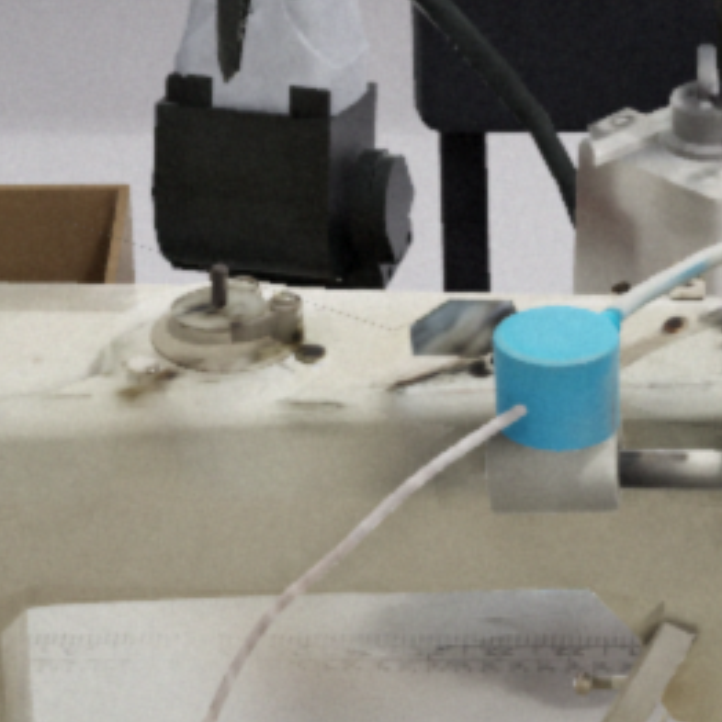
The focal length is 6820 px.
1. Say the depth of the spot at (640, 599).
About 2.19 meters.
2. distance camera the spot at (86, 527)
About 2.18 meters.
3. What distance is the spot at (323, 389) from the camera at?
About 2.17 meters.
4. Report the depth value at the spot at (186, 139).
About 2.46 meters.
